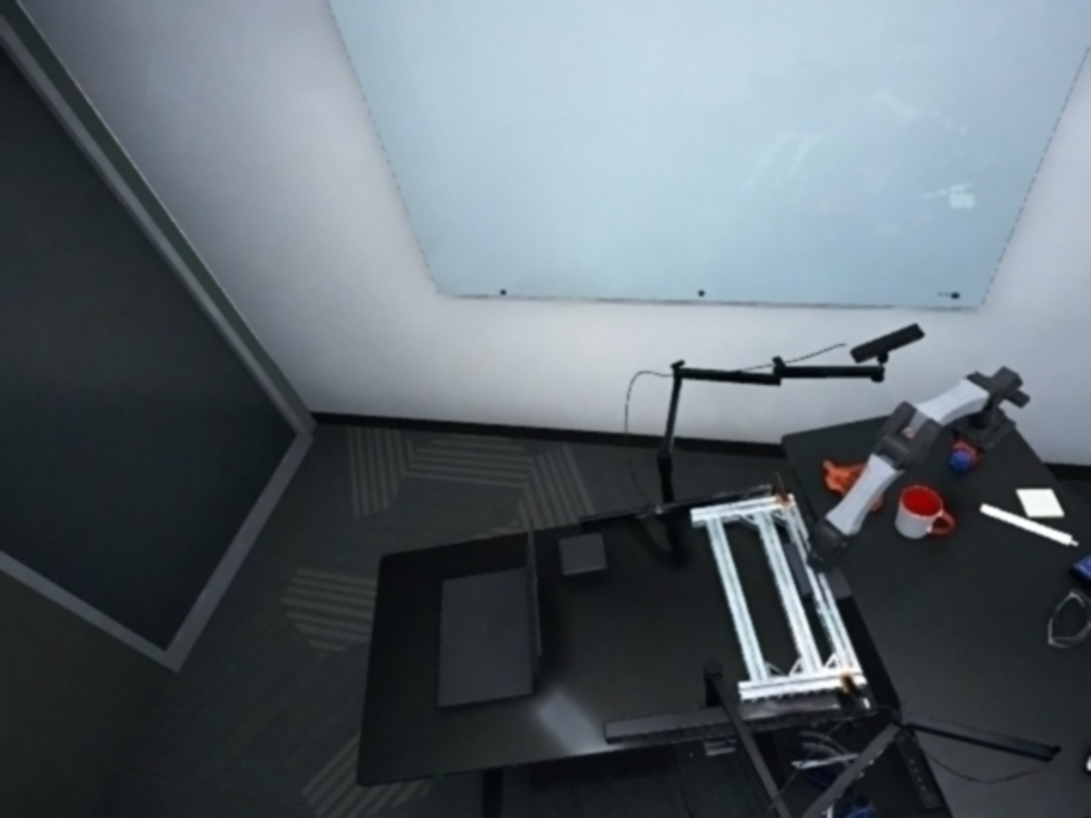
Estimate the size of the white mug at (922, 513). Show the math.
True size ≈ 11.6 cm
Endpoints: (917, 485), (926, 533)
Size in the image = sqrt((926 - 917)^2 + (533 - 485)^2) = 49 px
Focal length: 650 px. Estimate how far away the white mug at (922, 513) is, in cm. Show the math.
Distance from the camera = focal length * true size / size in the image = 650 * 11.6 / 49 = 153.9 cm
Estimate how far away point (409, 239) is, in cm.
239.4
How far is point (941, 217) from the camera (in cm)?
181.8
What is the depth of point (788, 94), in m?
1.673
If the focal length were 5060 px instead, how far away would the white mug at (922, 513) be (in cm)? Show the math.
Distance from the camera = focal length * true size / size in the image = 5060 * 11.6 / 49 = 1197.9 cm
